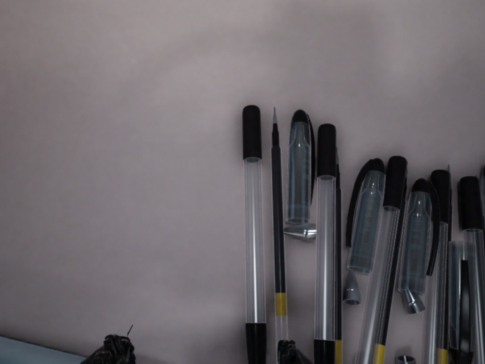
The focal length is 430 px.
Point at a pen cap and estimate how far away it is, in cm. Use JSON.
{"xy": [362, 245], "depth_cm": 20.2}
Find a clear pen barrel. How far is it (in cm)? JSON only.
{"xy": [251, 158], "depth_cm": 20.9}
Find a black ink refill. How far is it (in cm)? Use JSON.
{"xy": [279, 236], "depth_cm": 20.4}
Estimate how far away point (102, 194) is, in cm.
20.3
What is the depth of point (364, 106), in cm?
24.0
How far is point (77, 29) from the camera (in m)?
0.226
